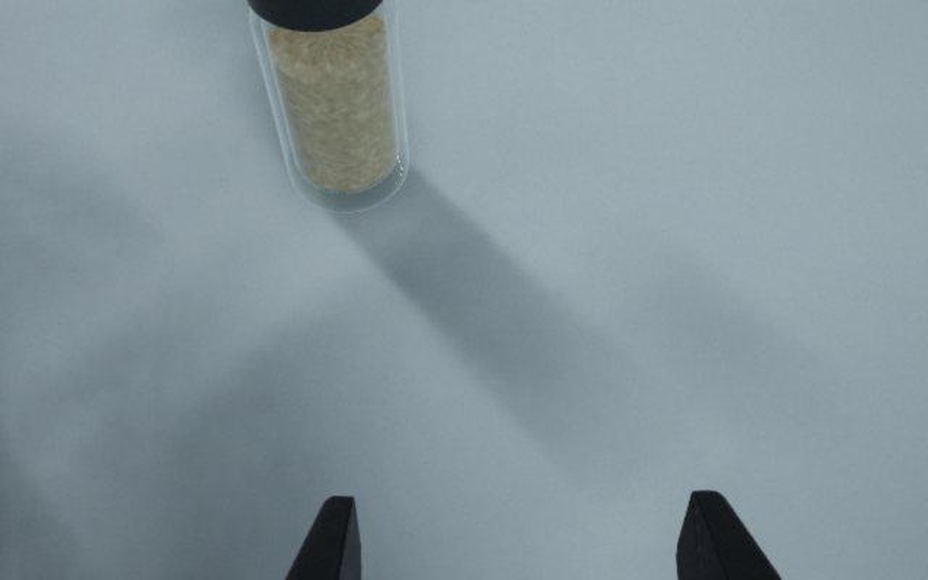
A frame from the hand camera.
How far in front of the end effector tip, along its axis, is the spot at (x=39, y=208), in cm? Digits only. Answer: 17
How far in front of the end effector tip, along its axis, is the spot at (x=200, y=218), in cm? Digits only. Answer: 17
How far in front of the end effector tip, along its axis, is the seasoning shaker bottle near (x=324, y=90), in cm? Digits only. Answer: 15
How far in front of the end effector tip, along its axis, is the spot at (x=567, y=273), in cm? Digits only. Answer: 15
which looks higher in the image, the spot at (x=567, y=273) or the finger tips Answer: the spot at (x=567, y=273)
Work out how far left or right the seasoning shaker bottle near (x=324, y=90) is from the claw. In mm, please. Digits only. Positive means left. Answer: +43
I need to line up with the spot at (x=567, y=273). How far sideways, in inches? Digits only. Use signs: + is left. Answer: -1
